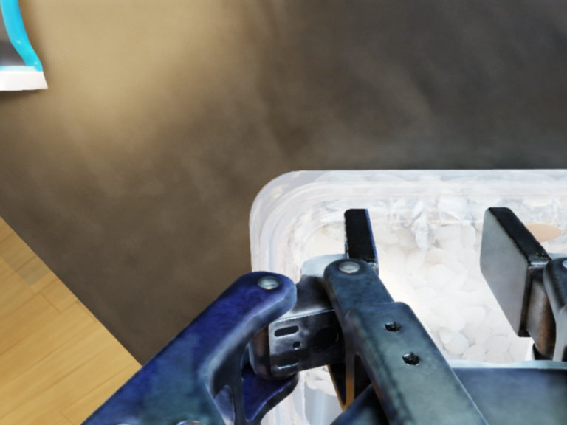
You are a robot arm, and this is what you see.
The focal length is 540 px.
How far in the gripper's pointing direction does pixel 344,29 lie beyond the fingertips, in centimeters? Approximately 9cm.
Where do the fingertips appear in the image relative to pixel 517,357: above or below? The fingertips appear above pixel 517,357 in the image.
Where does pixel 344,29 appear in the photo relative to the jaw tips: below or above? In the photo, pixel 344,29 is above the jaw tips.
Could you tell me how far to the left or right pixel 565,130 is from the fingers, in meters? Roughly 0.08m to the right.
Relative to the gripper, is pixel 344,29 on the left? yes
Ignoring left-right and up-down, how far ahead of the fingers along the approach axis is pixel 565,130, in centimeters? Still 9cm.
